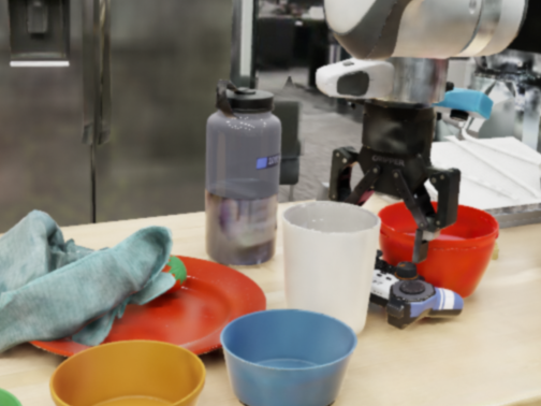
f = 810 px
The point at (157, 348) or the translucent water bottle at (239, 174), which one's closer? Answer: The point at (157, 348).
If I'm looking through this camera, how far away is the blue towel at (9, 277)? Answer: Approx. 76.4 cm.
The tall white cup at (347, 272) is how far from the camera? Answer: Approx. 78.0 cm.
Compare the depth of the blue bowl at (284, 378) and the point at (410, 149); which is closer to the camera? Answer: The blue bowl at (284, 378).
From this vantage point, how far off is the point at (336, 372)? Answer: Approx. 67.1 cm.
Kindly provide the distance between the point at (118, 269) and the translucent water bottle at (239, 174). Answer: Approx. 21.2 cm.
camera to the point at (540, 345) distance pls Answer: Approx. 82.0 cm.
